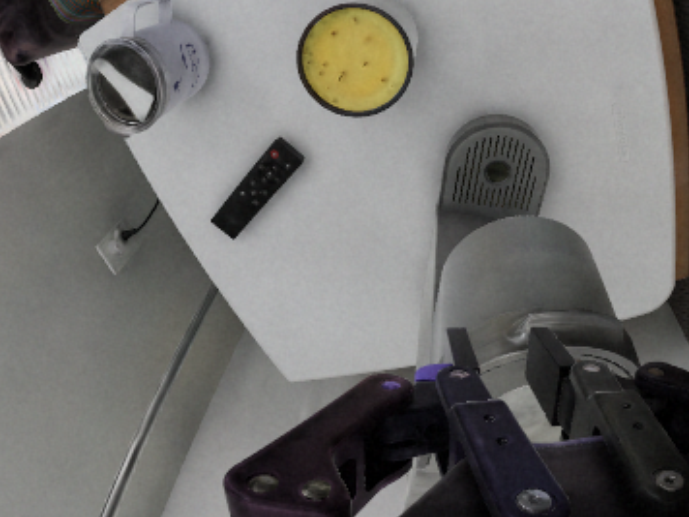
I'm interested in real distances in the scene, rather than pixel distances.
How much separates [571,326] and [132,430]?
0.964 m

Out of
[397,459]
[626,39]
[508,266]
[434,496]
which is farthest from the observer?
[626,39]

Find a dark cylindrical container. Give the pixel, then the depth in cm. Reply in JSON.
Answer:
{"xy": [368, 74], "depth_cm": 33.4}

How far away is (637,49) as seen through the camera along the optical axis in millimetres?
344

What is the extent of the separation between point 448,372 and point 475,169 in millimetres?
348

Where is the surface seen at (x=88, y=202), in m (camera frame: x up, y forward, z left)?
(0.107, 0.904, 0.566)

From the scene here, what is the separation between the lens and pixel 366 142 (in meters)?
0.468

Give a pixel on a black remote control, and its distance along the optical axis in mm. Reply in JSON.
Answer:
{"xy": [260, 182], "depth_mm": 508}

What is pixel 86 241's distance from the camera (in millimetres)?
885

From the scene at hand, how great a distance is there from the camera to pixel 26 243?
29.24 inches

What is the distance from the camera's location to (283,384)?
1.095 m

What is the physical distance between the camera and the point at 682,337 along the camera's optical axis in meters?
0.699

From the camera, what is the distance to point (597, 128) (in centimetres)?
40.4

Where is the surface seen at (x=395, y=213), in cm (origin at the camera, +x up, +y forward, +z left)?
(5.0, 51.5, -5.8)

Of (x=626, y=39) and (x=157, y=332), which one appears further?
(x=157, y=332)

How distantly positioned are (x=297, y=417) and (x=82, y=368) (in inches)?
18.50

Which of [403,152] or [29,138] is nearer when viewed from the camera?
[403,152]

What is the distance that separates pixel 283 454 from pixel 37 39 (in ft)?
3.062

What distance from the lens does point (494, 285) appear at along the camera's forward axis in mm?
230

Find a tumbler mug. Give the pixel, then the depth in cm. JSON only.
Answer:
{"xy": [184, 80], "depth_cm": 39.9}
